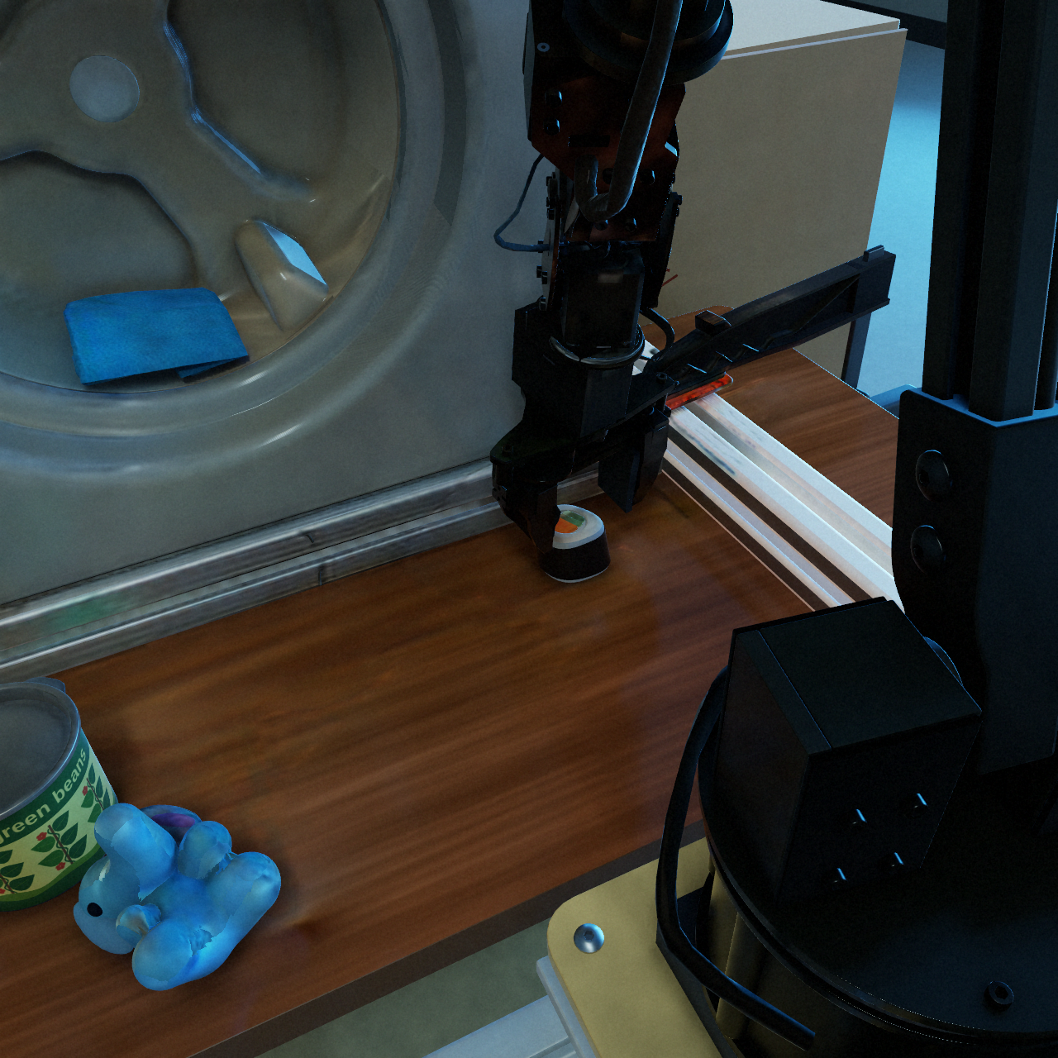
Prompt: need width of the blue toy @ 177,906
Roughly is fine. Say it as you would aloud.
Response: six centimetres

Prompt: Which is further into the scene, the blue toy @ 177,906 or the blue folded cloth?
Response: the blue folded cloth

